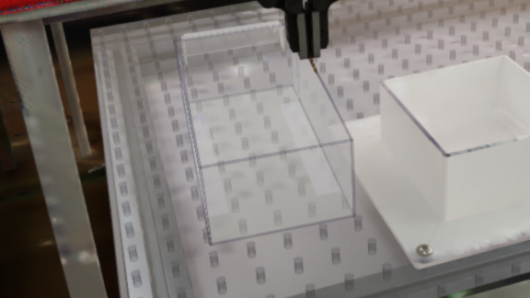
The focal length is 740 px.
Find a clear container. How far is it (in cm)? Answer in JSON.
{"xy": [261, 135], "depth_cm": 59.5}
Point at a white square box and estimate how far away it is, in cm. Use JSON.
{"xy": [493, 185], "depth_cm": 48.3}
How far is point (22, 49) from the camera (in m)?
1.110
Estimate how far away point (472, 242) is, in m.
0.465
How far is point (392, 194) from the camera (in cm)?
51.4
